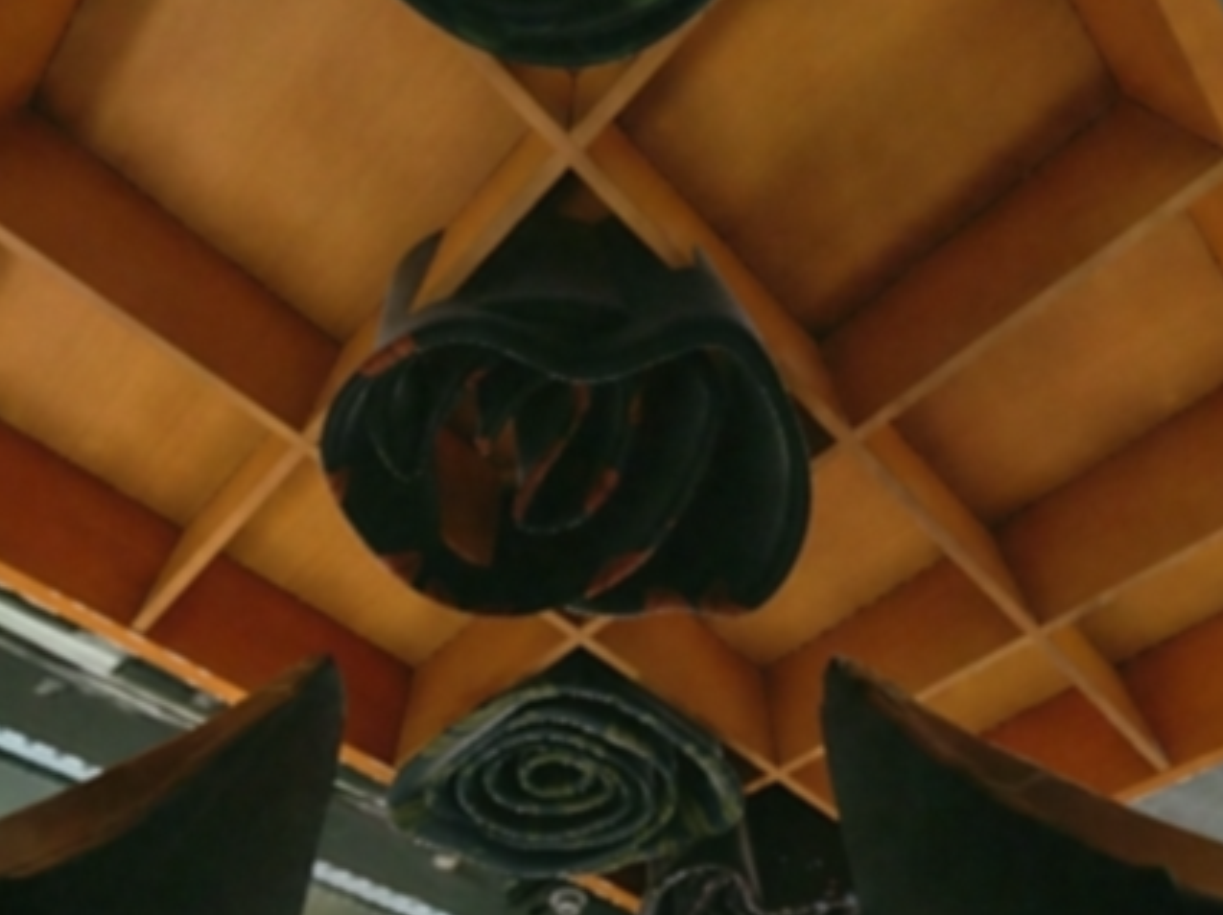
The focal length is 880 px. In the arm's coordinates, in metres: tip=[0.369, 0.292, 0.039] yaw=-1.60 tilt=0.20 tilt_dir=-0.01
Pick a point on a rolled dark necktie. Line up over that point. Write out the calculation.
Rolled dark necktie: at (715, 487)
Where the gripper would land: (585, 347)
Error right in the picture ≈ 0.030 m
Error up in the picture ≈ -0.015 m
Picture right, in the arm's axes = (cos(yaw), sin(yaw)) = (cos(-1.60), sin(-1.60)) = (-0.029, -1.000)
Picture up, in the arm's axes = (-sin(yaw), cos(yaw)) = (1.000, -0.029)
Move = error right * picture right + error up * picture up = 0.030 * (-0.029, -1.000) + (-0.015) * (1.000, -0.029) = (-0.016, -0.030) m
New position = tip + move = (0.369, 0.292) + (-0.016, -0.030) = (0.353, 0.262) m
Distance to move = sqrt((-0.016)^2 + (-0.030)^2) = 0.034 m
Lined up before moving (within 0.02 m)? 0.034 >= 0.02, so no
